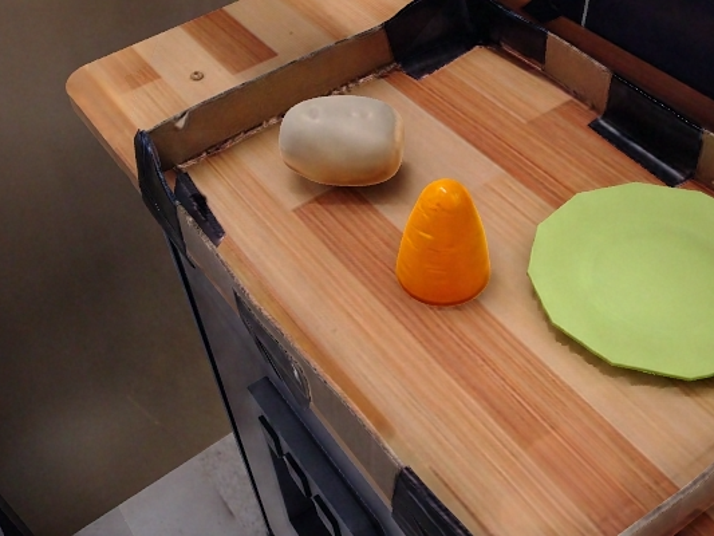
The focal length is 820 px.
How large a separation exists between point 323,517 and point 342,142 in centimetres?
18.2

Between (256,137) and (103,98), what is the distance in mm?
93

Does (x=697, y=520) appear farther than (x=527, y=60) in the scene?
No

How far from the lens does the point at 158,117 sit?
1.354ft

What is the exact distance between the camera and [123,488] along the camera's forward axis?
83.5 centimetres

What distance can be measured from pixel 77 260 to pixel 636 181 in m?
0.430

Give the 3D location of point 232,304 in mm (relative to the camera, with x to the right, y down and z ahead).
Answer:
(-52, 15, 339)

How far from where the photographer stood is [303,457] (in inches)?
15.80

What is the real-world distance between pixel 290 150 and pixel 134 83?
0.435ft

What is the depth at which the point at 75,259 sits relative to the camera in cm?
62.4

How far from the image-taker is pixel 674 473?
26.8 centimetres

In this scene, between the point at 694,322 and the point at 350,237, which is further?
the point at 350,237

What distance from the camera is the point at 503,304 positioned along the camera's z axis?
0.319m

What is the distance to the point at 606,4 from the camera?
421 mm

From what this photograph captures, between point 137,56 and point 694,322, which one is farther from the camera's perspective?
point 137,56

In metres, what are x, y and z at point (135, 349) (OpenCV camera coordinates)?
(-0.197, 0.072, 0.724)

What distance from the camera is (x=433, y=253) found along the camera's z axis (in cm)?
30.5
